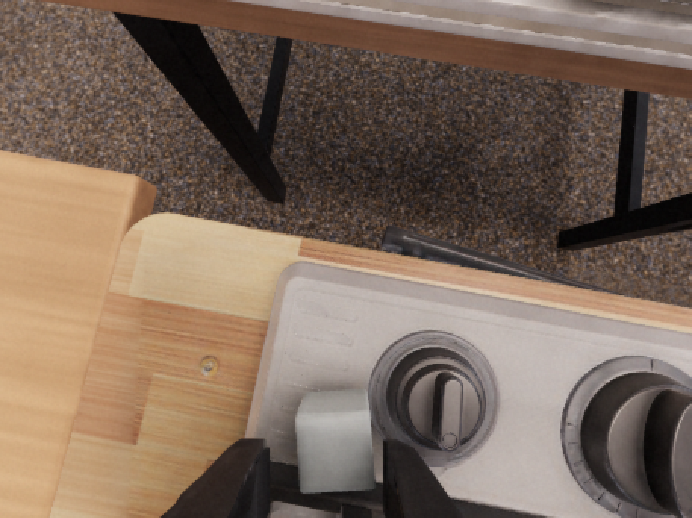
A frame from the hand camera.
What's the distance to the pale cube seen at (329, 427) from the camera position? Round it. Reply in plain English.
Depth: 10 centimetres.

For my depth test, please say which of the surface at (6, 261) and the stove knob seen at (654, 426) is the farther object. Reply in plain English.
Looks like the surface at (6, 261).

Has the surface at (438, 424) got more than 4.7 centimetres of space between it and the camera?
Yes

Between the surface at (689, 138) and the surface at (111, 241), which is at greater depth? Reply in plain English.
Farther: the surface at (689, 138)

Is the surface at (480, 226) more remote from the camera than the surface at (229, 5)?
Yes

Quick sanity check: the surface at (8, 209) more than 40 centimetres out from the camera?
No

